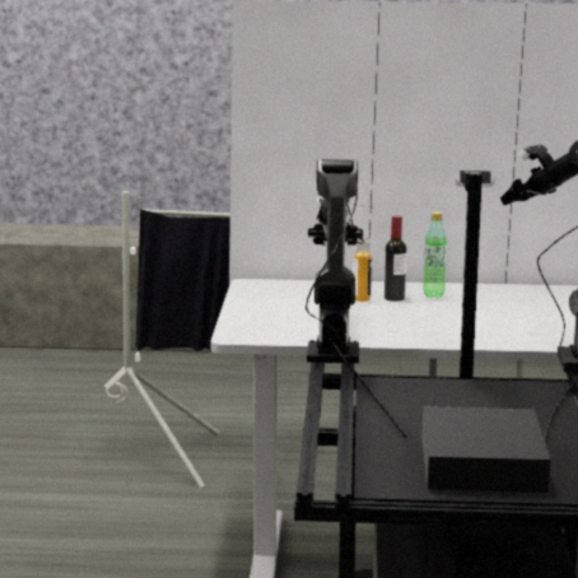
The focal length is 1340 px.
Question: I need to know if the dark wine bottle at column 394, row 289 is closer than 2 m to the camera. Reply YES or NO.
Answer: NO

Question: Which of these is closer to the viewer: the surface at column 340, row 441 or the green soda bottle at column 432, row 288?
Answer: The surface at column 340, row 441

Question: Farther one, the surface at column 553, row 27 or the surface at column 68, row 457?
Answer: The surface at column 68, row 457

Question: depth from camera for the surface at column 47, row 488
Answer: 4.29 m

